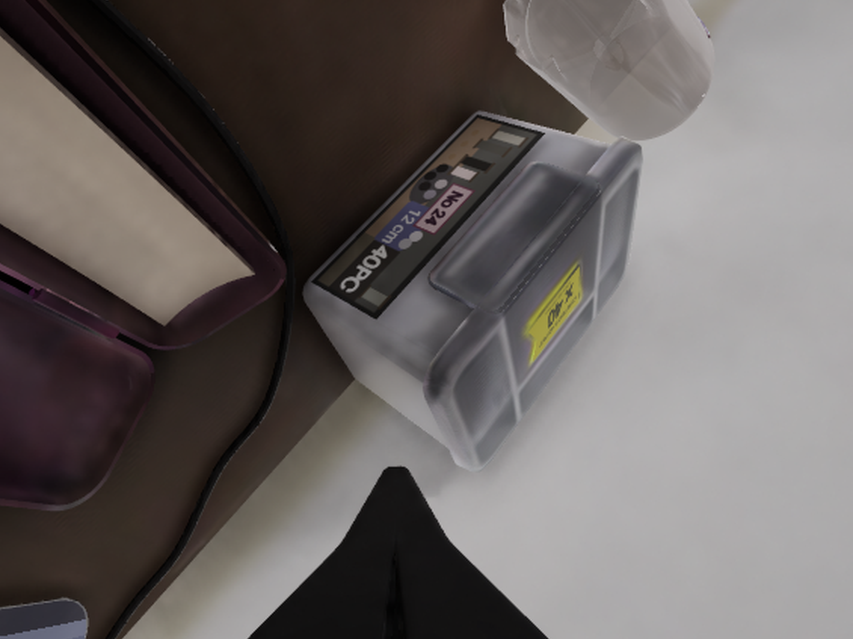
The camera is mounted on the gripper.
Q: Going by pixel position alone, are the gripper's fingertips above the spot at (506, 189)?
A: No.
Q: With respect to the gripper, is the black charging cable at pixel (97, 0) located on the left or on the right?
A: Left.
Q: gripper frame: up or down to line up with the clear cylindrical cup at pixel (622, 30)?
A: Up.
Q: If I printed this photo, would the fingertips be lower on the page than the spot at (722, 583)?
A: No.
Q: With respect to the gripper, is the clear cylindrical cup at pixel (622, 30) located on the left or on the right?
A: Right.
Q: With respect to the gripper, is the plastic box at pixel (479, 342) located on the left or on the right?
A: Right.
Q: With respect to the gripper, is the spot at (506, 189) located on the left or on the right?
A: Right.
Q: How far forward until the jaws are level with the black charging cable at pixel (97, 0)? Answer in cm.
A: 6.5 cm.
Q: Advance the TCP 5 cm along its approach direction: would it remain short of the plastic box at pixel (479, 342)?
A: Yes.
